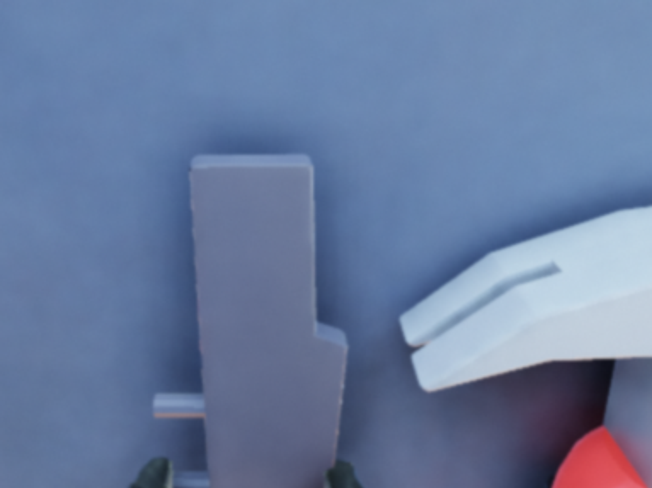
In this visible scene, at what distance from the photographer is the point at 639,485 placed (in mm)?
94

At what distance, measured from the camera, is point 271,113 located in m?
0.078

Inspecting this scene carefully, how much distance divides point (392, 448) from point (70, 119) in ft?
0.287

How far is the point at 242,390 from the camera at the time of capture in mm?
80

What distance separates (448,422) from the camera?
109 mm

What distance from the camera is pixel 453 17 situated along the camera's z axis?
0.076 m

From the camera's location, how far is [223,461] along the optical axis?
8.6 centimetres

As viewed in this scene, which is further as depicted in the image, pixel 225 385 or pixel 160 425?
pixel 160 425

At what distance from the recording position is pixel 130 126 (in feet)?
0.247

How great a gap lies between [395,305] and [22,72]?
7.0 cm

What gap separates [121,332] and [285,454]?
0.119 feet

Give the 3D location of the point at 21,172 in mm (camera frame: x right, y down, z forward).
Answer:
(-48, -11, 75)

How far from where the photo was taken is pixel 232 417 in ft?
0.269

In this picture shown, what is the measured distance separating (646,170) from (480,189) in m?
0.024

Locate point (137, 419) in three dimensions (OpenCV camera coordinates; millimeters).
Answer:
(-39, 36, 99)

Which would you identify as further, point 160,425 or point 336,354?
point 160,425
